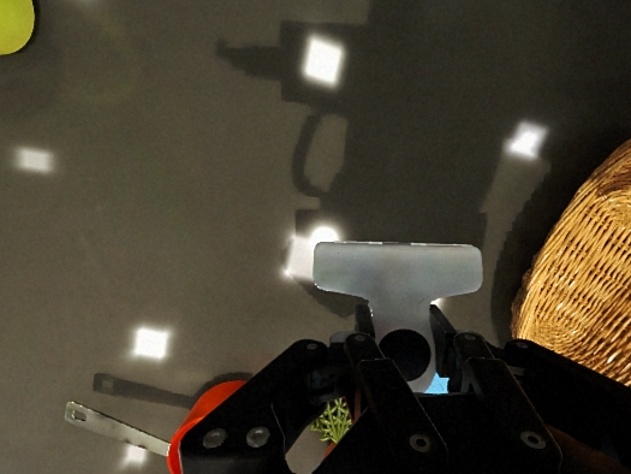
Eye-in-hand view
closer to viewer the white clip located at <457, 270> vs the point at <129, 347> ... The white clip located at <457, 270>
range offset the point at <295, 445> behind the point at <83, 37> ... 4.1 cm
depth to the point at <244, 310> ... 26.9 cm
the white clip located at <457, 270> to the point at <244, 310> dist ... 18.1 cm
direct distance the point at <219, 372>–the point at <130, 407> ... 8.7 cm
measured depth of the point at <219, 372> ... 28.0 cm
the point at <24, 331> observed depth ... 28.6 cm
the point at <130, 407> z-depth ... 29.1 cm
